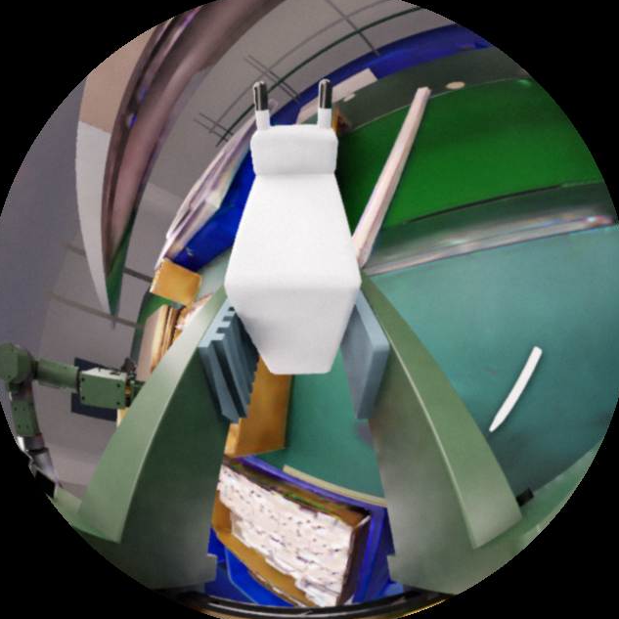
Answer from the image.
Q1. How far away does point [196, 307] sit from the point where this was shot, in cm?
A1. 48.9 centimeters.

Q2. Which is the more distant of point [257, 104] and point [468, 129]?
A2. Point [468, 129].

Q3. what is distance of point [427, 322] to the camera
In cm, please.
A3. 22.1 centimeters.

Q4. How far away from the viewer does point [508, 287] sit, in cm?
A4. 16.5 centimeters.

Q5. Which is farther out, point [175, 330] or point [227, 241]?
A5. Point [175, 330].

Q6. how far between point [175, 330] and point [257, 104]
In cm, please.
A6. 63.0 centimeters.

